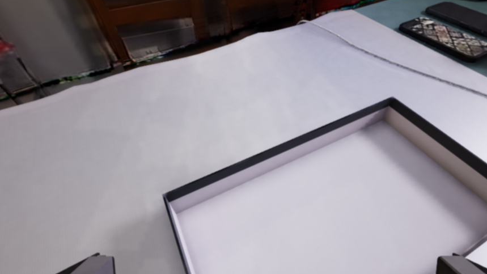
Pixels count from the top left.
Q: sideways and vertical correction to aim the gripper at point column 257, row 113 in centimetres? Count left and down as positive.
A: [1.2, -4.1]
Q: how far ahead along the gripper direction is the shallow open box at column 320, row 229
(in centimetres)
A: 16.9
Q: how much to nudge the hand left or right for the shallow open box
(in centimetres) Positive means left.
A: -5.5
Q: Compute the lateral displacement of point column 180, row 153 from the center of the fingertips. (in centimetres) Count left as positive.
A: 11.4
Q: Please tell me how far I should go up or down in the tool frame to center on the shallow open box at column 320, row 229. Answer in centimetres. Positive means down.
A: 7.3
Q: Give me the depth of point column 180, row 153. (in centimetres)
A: 34.4
